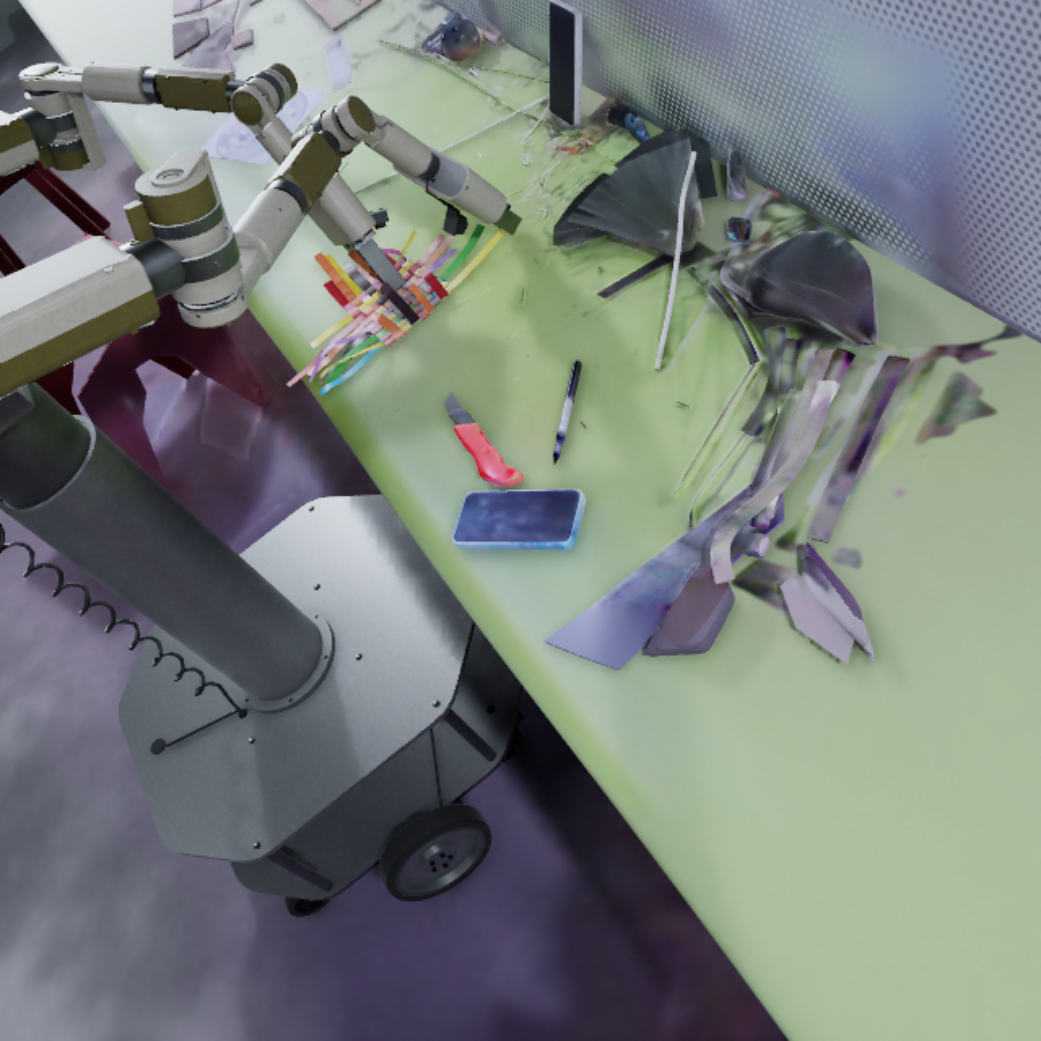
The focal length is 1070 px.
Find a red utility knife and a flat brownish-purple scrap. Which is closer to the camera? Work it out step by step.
Red utility knife: pixel (508, 475), depth: about 125.4 cm
Flat brownish-purple scrap: pixel (703, 599), depth: about 105.0 cm
Comparison: 105.0 < 125.4
Closer to the camera: flat brownish-purple scrap
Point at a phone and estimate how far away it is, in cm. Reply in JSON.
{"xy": [516, 518], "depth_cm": 121.6}
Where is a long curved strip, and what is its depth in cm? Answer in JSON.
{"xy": [817, 376], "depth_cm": 116.9}
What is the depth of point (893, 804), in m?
0.901
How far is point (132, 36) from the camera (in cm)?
250.3
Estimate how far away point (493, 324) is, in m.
1.440
